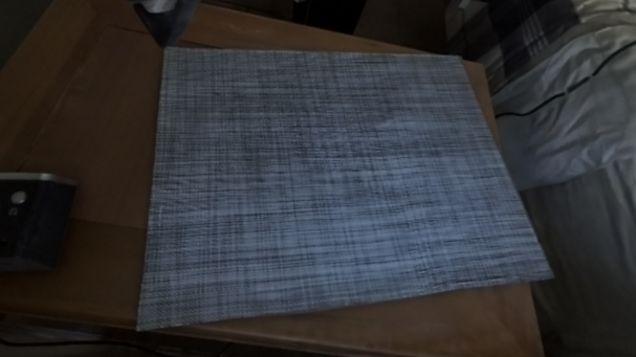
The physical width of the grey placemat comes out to 444mm.
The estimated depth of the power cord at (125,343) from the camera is 359mm.
